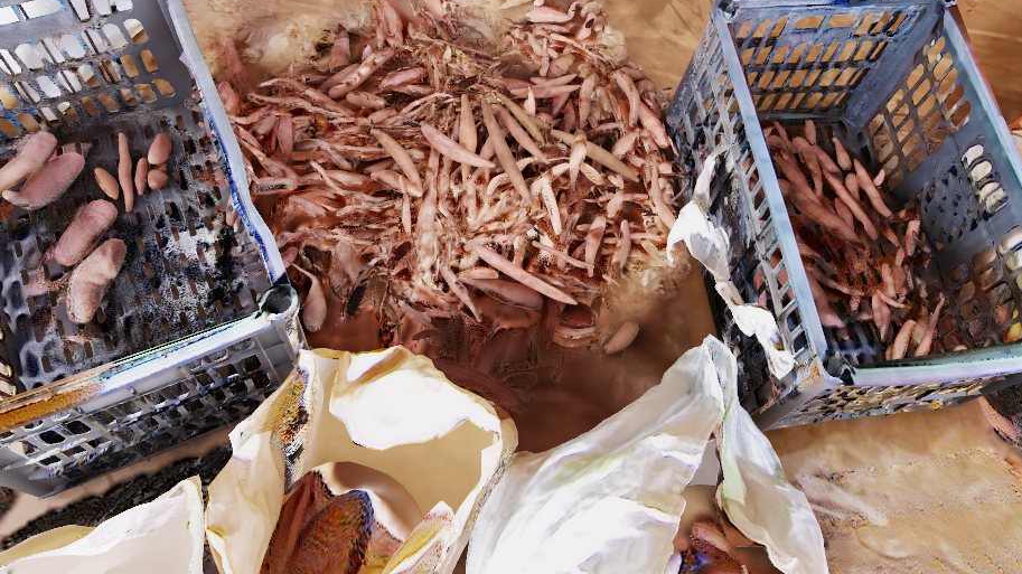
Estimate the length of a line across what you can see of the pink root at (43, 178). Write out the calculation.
Physical span ≈ 7.4 cm
Edges: (17, 153), (60, 195)
Span in the image = √((60 − 17)² + (195 − 153)²) = 60 px
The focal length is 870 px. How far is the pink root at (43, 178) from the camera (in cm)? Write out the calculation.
Depth = focal length × physical span / span in the image = 870 × 7.4 / 60 = 107.3 cm
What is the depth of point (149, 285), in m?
1.089
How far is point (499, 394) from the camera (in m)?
1.060
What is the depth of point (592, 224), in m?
1.166
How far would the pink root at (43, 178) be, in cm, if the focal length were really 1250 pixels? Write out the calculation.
Depth = focal length × physical span / span in the image = 1250 × 7.4 / 60 = 154.2 cm
